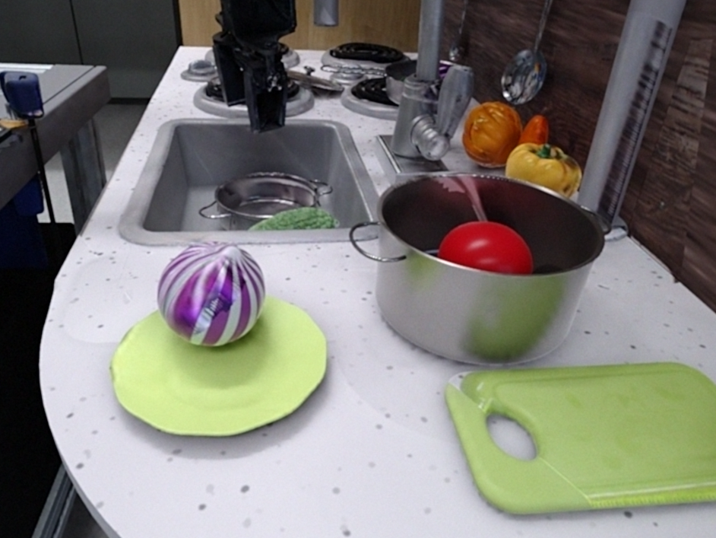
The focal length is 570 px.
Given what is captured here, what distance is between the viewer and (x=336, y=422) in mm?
246

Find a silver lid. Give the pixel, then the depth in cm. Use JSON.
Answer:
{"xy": [310, 80], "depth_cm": 64.8}

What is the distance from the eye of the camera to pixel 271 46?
1.205ft

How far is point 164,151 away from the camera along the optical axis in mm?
482

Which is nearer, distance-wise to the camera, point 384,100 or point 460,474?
point 460,474

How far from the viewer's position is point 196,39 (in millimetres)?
840

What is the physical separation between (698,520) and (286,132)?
46.5 centimetres

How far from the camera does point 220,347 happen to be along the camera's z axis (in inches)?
10.92

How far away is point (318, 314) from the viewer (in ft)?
1.015

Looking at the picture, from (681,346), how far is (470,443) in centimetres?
15.0

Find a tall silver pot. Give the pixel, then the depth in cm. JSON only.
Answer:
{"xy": [489, 319], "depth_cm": 26.1}

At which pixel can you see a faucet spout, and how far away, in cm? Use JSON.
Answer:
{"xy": [432, 36], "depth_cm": 42.8}

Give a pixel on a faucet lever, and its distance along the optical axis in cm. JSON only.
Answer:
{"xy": [448, 115], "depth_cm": 41.8}

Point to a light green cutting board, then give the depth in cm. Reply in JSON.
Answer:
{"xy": [590, 440], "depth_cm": 23.6}

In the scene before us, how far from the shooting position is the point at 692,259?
35.0 cm

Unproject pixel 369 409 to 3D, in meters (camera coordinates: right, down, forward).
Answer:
(0.005, 0.062, 0.253)

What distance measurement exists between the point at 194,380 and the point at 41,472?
0.401m

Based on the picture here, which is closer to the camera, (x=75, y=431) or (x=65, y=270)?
(x=75, y=431)

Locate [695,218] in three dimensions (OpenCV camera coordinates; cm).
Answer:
(20.3, -3.1, 34.6)

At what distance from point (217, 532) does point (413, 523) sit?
7.0 cm

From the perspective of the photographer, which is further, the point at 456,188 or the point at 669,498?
the point at 456,188

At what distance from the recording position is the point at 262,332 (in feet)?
0.943
